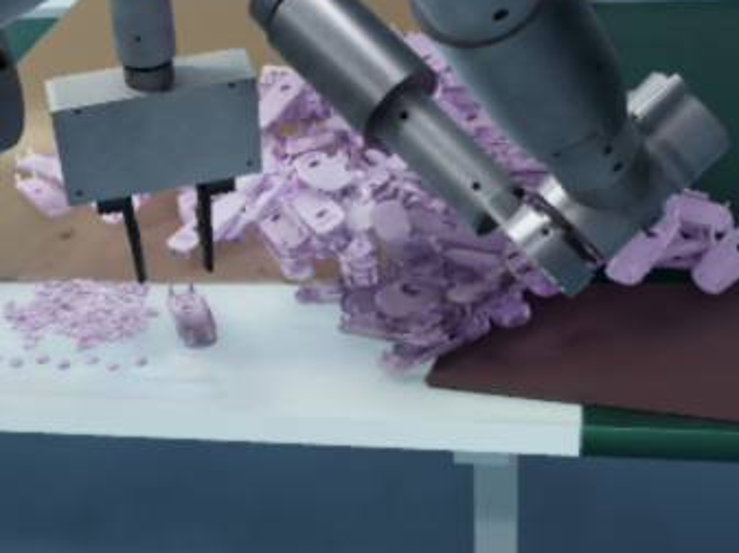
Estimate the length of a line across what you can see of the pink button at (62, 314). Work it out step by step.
Real span: about 13.3 cm
Opposite edges: (2, 314), (160, 314)
Span in the image = 160 - 2 = 158 px
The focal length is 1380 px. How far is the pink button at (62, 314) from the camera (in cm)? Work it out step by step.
Depth = focal length * real span / span in the image = 1380 * 13.3 / 158 = 116.2 cm
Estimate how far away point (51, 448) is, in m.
2.283
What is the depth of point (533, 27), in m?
0.568
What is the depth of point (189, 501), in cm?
212.8
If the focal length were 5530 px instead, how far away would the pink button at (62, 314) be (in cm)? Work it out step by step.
Depth = focal length * real span / span in the image = 5530 * 13.3 / 158 = 465.5 cm
